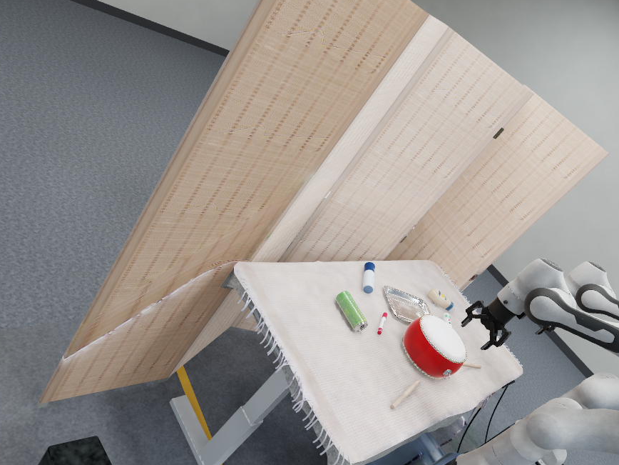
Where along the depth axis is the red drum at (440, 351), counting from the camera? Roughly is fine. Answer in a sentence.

I'd estimate 1.7 m.

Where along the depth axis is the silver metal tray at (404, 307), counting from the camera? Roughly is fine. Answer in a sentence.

I'd estimate 2.1 m.

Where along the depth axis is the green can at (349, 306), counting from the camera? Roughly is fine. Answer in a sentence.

I'd estimate 1.7 m.

